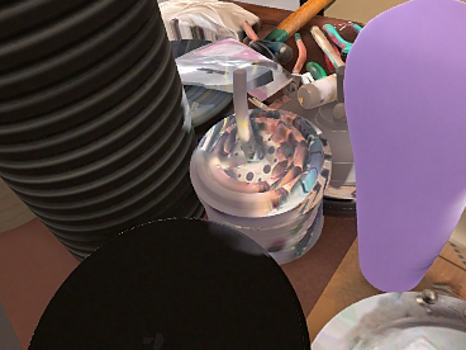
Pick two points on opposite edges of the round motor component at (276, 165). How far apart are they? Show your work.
Real size ≈ 12.1 cm
Endpoints: (207, 131), (325, 190)
Size in pixels = √((325 − 207)² + (190 − 131)²) = 132 px
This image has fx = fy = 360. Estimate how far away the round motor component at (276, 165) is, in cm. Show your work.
Depth = focal length × real size / size in pixels = 360 × 12.1 / 132 = 33.0 cm
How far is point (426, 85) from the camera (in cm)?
15.6
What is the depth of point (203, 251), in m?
0.28
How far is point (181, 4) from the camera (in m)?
0.61
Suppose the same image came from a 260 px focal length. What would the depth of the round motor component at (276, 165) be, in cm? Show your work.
Depth = focal length × real size / size in pixels = 260 × 12.1 / 132 = 23.8 cm
